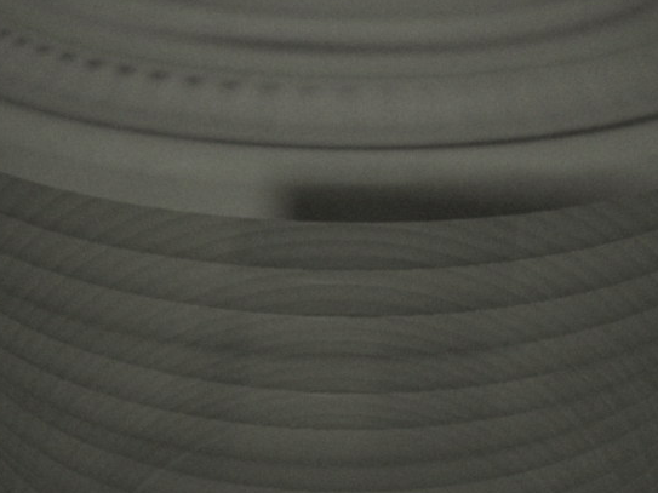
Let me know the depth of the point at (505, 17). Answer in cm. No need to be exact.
roughly 6 centimeters
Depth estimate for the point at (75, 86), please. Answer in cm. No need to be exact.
roughly 6 centimeters
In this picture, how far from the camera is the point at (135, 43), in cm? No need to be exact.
roughly 6 centimeters
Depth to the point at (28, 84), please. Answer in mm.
roughly 63 millimeters
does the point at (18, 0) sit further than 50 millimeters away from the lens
yes
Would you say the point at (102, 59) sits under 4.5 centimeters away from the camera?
no
